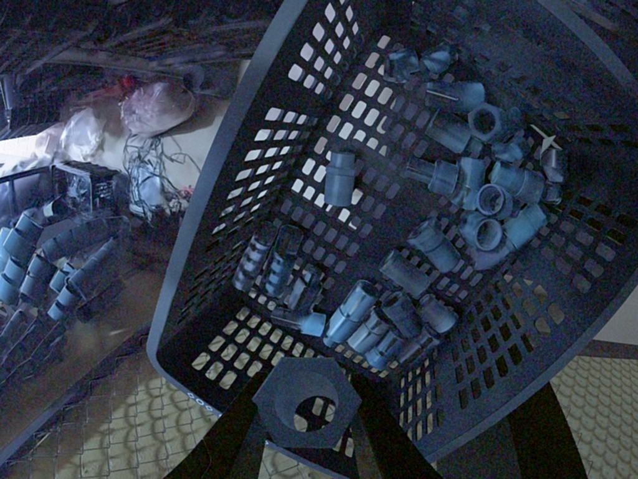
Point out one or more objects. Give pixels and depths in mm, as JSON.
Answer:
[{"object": "dark basket", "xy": [190, 332], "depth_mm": 322}, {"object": "grey blue pipe fitting", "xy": [284, 387], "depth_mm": 85}, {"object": "plastic bag", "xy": [134, 102], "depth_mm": 807}]

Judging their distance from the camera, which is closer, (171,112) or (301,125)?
(301,125)

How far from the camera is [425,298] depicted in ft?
1.15

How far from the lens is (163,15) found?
0.38 m

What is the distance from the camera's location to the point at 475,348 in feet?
0.90

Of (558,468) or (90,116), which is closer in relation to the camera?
(558,468)

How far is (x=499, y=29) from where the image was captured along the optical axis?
15.3cm

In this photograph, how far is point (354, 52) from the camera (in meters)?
0.28

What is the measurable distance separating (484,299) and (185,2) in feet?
2.17

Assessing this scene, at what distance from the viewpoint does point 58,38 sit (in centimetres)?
22.2

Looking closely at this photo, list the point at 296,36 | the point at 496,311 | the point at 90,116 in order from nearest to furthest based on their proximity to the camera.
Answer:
1. the point at 296,36
2. the point at 496,311
3. the point at 90,116

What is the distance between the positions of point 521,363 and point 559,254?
11.3cm

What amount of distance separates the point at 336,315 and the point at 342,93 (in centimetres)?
26.4

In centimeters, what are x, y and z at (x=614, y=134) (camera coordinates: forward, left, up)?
(14.3, -23.9, 8.5)

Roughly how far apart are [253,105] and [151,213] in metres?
1.20

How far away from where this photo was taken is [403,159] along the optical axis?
12.15 inches

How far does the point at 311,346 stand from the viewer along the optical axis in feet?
1.38

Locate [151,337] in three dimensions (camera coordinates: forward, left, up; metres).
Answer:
(0.253, 0.168, -0.098)
